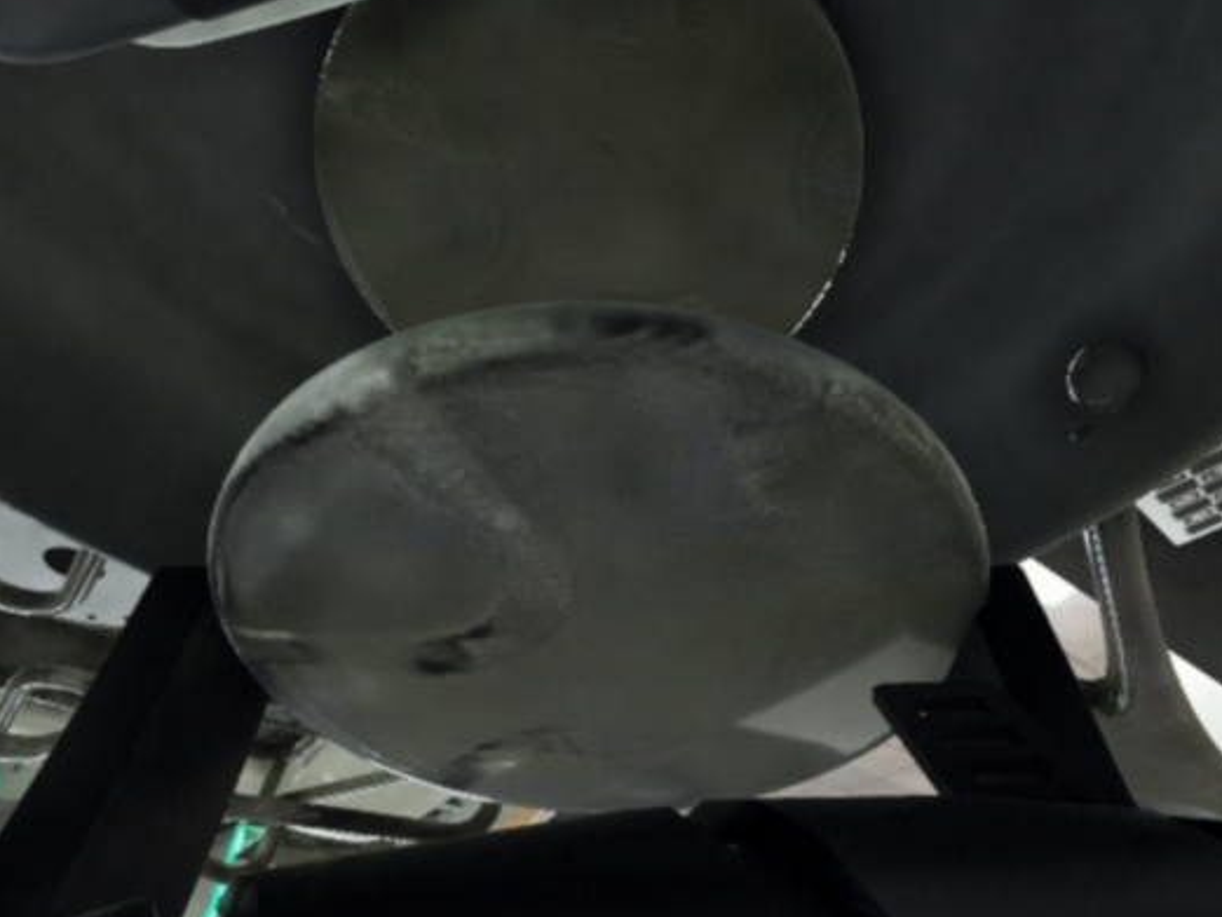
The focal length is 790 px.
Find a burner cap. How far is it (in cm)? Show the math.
Location: (723, 575)
Edge pixels: (209, 557), (989, 557)
Size in pixels = 989 - 209 = 780 px
True size ≈ 7.6 cm
Depth = focal length × true size / size in pixels = 790 × 7.6 / 780 = 7.7 cm
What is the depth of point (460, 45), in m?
0.106
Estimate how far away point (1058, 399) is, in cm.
13.2
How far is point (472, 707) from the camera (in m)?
0.094
